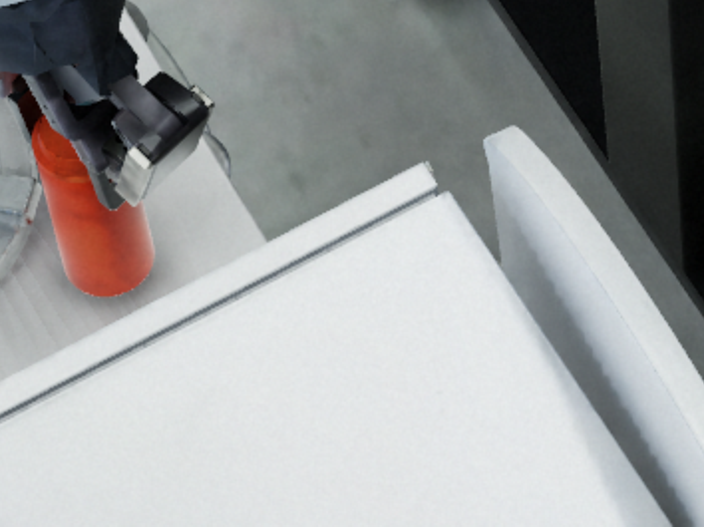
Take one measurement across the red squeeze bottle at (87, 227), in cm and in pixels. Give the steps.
Actual size ~ 3.5 cm
Opposite edges: (55, 236), (144, 213)
Size in the image = sqrt((144 - 55)**2 + (236 - 213)**2) = 92 px
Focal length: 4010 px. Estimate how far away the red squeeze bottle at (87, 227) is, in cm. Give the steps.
Depth = focal length * actual size / size in the image = 4010 * 3.5 / 92 = 152.6 cm
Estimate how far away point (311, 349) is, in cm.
106.6
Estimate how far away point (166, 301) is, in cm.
107.7
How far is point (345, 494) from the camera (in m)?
1.042
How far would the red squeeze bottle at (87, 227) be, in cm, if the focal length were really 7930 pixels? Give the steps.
Depth = focal length * actual size / size in the image = 7930 * 3.5 / 92 = 301.7 cm
